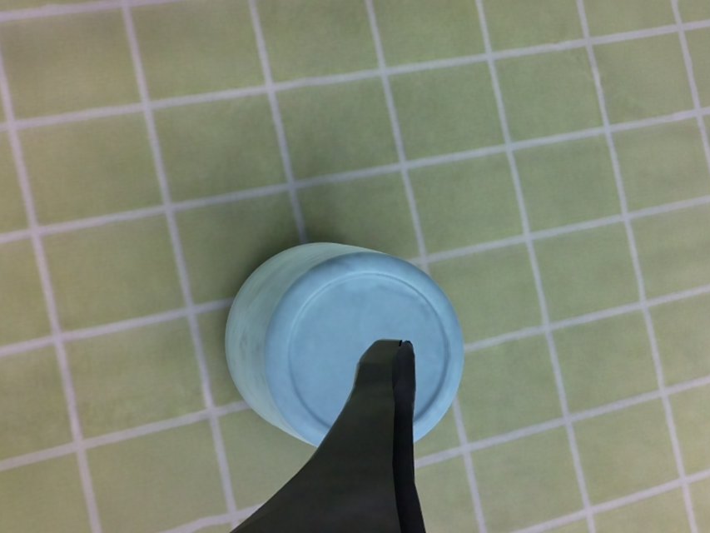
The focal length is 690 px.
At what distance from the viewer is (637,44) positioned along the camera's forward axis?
0.30 meters

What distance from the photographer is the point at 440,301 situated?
194 mm

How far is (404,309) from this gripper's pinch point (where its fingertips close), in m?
0.08

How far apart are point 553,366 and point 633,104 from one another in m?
0.12

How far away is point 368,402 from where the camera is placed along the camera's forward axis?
0.09m

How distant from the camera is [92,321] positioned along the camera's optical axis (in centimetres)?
25.5

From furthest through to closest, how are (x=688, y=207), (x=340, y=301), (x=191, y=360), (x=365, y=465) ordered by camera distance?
(x=688, y=207), (x=191, y=360), (x=340, y=301), (x=365, y=465)

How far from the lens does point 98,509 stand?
25.2cm

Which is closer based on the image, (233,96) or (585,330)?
(233,96)

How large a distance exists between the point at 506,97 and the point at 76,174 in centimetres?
17.6

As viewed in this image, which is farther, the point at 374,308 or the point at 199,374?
the point at 199,374

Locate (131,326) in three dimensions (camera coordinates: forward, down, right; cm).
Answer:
(25.7, 2.2, -8.3)

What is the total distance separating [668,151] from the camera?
1.003 feet

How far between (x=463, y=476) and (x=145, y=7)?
0.22 metres

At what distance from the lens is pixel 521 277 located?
0.948 feet

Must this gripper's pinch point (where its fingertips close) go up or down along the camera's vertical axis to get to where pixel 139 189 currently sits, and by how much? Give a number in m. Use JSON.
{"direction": "up", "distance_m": 0.048}

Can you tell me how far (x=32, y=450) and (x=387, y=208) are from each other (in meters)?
0.16

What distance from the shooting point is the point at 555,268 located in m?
0.29

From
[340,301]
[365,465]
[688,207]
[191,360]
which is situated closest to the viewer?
[365,465]

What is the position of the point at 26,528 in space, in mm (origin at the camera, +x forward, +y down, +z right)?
(247, 93, -117)

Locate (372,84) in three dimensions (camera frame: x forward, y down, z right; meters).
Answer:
(0.280, -0.074, 0.007)

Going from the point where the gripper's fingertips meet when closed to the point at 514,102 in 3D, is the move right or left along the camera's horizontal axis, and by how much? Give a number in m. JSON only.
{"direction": "right", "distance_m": 0.021}

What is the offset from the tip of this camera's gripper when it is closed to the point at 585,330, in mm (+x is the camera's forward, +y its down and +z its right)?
(178, 8, 52)

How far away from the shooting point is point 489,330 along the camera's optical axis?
28.5cm

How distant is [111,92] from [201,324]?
0.09 m

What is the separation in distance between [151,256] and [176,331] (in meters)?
0.03

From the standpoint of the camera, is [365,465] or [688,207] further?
[688,207]
